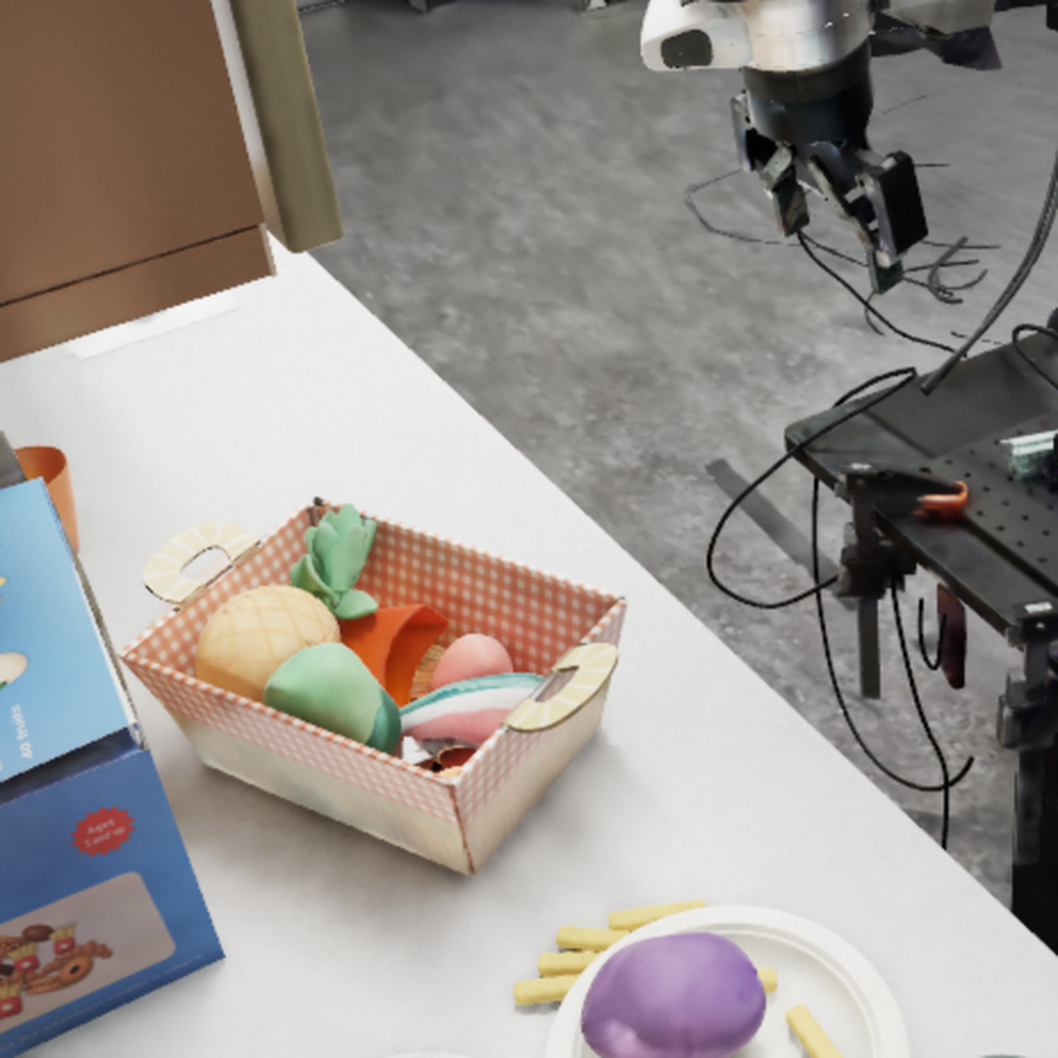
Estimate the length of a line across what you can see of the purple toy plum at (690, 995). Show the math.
Actual span ≈ 8.9 cm
Opposite edges: (586, 995), (765, 995)
Span in pixels = 765 − 586 = 179 px
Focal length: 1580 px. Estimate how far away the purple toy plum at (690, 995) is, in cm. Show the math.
Distance = focal length × actual span / span in pixels = 1580 × 8.9 / 179 = 78.6 cm
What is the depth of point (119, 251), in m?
0.442
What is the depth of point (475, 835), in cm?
89.4
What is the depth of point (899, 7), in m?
0.899
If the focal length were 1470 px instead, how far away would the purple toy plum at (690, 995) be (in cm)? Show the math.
Distance = focal length × actual span / span in pixels = 1470 × 8.9 / 179 = 73.1 cm
